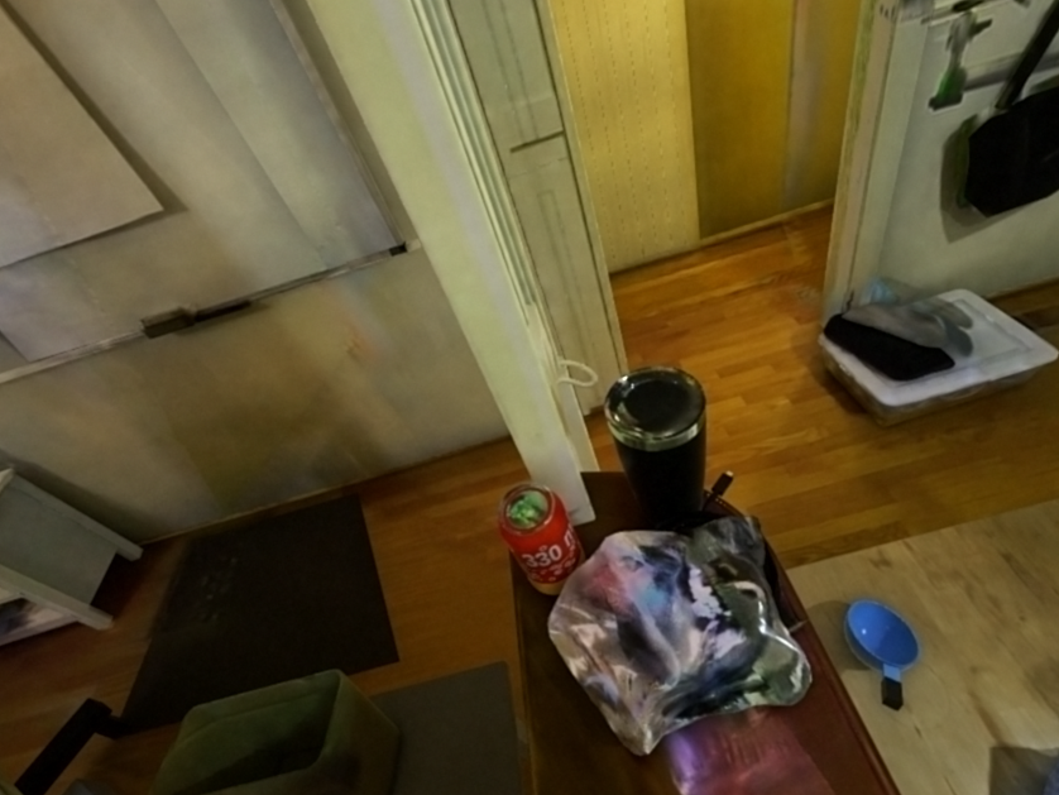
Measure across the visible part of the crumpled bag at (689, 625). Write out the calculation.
Physical size: about 19.6 cm
Endpoints: (580, 685), (778, 577)
Apparent size = sqrt((778 - 580)^2 + (685 - 577)^2) = 226 px
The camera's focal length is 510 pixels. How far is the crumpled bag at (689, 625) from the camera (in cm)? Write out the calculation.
Depth = focal length * physical size / apparent size = 510 * 19.6 / 226 = 44.2 cm
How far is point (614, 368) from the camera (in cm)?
193.1
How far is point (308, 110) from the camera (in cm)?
122.3
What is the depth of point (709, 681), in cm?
39.5
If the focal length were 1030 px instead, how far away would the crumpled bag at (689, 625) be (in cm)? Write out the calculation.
Depth = focal length * physical size / apparent size = 1030 * 19.6 / 226 = 89.3 cm
